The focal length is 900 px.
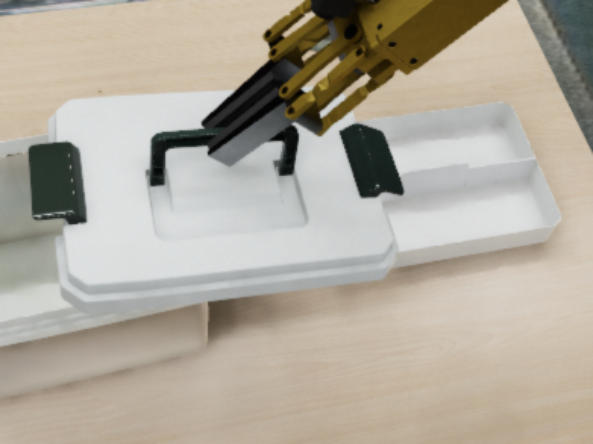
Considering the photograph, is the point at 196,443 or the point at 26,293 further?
the point at 26,293

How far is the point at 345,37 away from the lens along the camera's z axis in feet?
1.832

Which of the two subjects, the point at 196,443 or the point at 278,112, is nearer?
the point at 278,112

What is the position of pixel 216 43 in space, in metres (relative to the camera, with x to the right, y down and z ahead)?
(-0.089, -0.200, 1.001)

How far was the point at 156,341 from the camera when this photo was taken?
0.752 m

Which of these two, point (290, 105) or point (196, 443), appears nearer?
point (290, 105)

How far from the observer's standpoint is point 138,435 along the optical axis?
29.79 inches

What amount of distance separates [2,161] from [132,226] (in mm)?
193

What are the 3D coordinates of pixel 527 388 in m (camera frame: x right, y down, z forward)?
(0.206, 0.149, 0.793)

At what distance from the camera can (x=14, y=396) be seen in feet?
2.530

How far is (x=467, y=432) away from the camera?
2.522 feet

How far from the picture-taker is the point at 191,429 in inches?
29.97

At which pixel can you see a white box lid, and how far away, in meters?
(123, 188), 0.641 meters

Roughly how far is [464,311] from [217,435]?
253mm

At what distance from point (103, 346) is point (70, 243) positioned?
151 millimetres

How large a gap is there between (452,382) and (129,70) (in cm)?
47.7

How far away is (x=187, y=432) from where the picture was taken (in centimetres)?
76.0

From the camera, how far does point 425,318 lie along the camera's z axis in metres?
0.826
